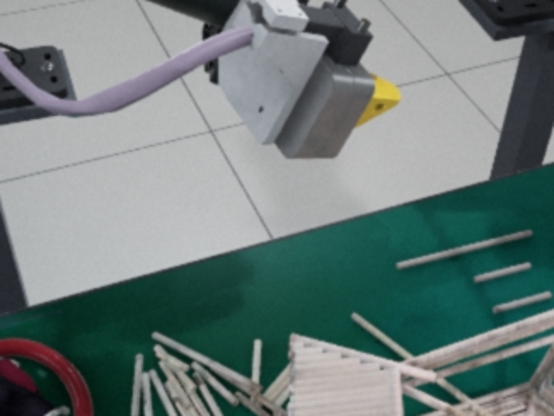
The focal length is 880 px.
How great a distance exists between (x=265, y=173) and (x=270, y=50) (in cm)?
152.2

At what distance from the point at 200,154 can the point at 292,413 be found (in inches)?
56.95

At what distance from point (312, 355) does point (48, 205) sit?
1368 millimetres

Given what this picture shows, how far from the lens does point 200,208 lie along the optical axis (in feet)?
5.758

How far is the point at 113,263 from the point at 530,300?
1128 mm

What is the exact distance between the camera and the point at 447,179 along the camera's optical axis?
72.08 inches

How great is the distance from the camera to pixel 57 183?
1.797 m

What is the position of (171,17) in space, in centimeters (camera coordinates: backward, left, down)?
(-223.1, 26.4, -47.8)

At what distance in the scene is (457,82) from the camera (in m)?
2.073

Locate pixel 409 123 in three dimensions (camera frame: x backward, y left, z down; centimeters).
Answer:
(-195.9, -29.9, -19.0)

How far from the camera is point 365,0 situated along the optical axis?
7.604 ft

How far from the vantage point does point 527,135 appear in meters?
1.024

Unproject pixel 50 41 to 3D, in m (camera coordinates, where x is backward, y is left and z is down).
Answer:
(-2.142, 0.538, -0.397)

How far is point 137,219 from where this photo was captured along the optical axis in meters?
1.732

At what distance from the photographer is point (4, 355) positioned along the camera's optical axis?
59.1 cm

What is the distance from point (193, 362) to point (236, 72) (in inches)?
11.08

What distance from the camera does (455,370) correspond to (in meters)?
0.499
